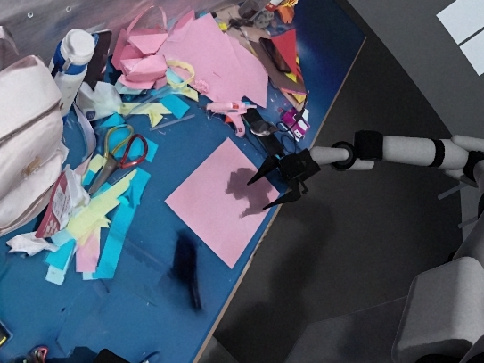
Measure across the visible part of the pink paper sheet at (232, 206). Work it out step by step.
Real size: about 20.9 cm
Opposite edges: (196, 169), (256, 230)
Size in pixels = sqrt((256 - 196)^2 + (230 - 169)^2) = 86 px
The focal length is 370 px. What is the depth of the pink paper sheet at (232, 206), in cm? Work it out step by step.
Depth = focal length * real size / size in pixels = 370 * 20.9 / 86 = 89.9 cm
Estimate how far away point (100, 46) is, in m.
0.693
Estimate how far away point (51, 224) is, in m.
0.502
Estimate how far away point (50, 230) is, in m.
0.503
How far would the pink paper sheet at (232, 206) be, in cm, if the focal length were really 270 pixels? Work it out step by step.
Depth = focal length * real size / size in pixels = 270 * 20.9 / 86 = 65.6 cm
